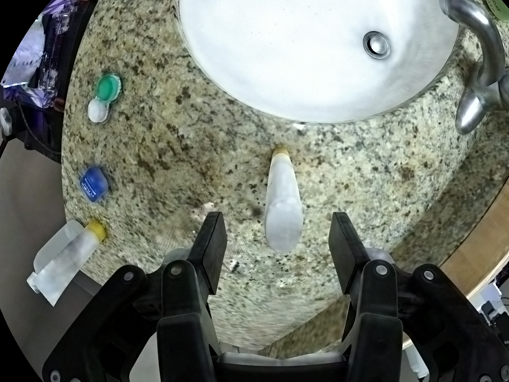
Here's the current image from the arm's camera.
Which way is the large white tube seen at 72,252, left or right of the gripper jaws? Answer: Left, judging by the image.
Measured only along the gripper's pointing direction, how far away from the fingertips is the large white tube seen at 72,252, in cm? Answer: It's 3.7 cm.
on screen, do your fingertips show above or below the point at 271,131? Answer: In the 2D image, the fingertips are below the point at 271,131.
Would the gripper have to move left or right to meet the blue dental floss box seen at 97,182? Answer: The blue dental floss box seen at 97,182? left.
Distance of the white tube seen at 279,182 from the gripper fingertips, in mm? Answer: Around 24 mm, I'd say.
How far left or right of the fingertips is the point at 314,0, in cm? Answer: It's 6.2 cm to the right.
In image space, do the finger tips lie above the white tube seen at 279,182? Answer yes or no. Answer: No.
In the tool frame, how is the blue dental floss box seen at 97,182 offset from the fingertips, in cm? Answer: It's 24.5 cm to the left, 1.5 cm down and 9.9 cm forward.
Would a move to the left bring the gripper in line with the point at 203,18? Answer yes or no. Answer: yes
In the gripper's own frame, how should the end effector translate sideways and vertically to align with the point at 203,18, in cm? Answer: In the gripper frame, pointing the fingers straight at the point at 203,18 calls for a shift of 9.5 cm to the left and 18.1 cm up.
